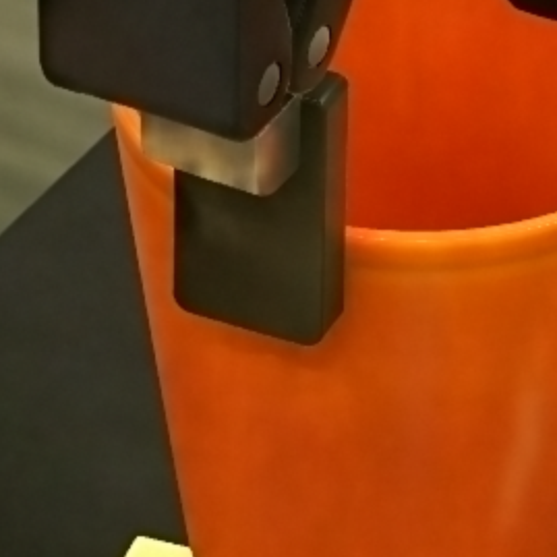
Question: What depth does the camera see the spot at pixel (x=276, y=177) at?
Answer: around 585 millimetres

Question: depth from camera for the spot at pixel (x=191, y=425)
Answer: around 646 millimetres

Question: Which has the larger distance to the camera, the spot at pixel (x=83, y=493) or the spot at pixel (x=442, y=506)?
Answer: the spot at pixel (x=83, y=493)

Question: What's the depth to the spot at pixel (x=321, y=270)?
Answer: around 599 millimetres

